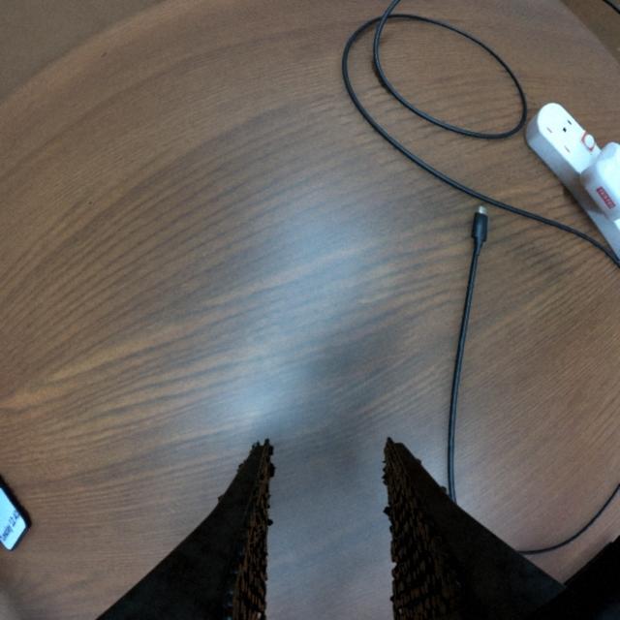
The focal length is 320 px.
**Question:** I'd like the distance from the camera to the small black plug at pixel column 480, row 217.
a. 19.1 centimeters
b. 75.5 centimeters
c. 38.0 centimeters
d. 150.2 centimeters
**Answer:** a.

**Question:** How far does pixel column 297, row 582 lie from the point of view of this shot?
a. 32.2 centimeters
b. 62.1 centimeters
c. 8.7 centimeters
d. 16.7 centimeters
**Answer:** d.

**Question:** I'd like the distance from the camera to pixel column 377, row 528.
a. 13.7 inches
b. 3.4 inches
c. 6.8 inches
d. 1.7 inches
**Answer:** c.

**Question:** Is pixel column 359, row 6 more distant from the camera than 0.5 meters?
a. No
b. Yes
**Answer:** a.

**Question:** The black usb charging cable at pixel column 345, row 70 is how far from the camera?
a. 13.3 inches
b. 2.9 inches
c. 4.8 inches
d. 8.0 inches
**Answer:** d.

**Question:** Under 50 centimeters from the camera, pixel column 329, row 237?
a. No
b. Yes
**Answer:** b.

